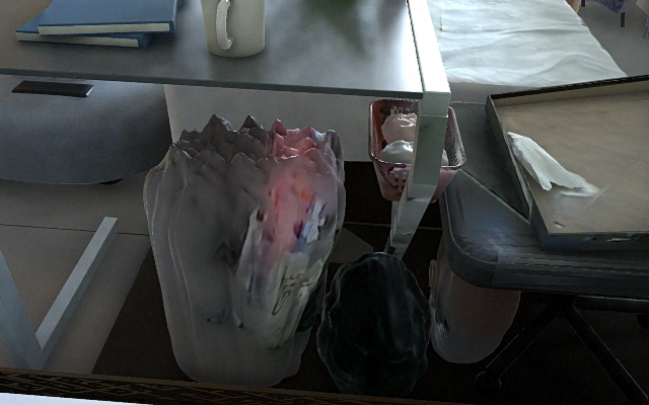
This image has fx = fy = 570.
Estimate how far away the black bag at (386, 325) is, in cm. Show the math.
Real size ≈ 18.4 cm
Edge pixels: (321, 318), (430, 330)
Apparent size = √((430 - 321)² + (330 - 318)²) = 110 px
Depth = focal length × real size / apparent size = 570 × 18.4 / 110 = 95.3 cm
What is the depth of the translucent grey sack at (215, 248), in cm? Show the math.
Real size ≈ 25.8 cm
Edge pixels: (151, 243), (330, 257)
Apparent size = √((330 - 151)² + (257 - 243)²) = 180 px
Depth = focal length × real size / apparent size = 570 × 25.8 / 180 = 81.7 cm
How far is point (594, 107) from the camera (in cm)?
102.6
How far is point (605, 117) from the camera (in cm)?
99.4
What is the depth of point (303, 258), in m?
0.80
